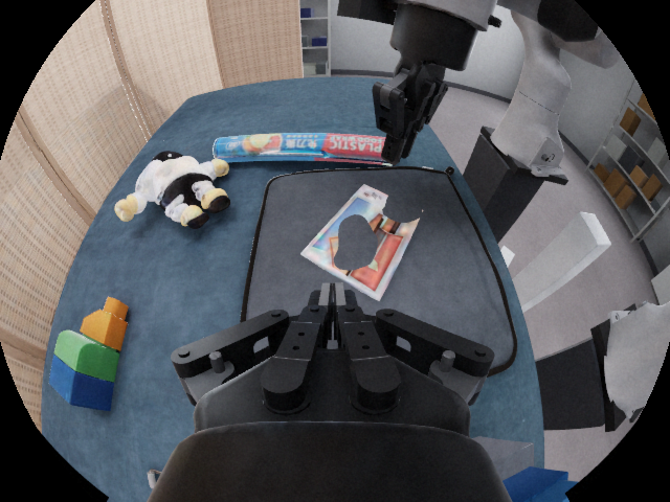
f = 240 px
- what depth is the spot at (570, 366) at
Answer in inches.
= 8.3
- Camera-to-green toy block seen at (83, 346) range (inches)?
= 5.1
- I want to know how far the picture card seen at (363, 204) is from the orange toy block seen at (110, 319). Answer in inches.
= 13.5
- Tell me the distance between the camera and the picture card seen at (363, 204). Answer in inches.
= 11.8
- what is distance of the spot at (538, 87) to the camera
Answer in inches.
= 10.0
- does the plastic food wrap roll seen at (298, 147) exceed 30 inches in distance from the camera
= Nope.
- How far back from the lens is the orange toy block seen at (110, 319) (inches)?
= 7.0
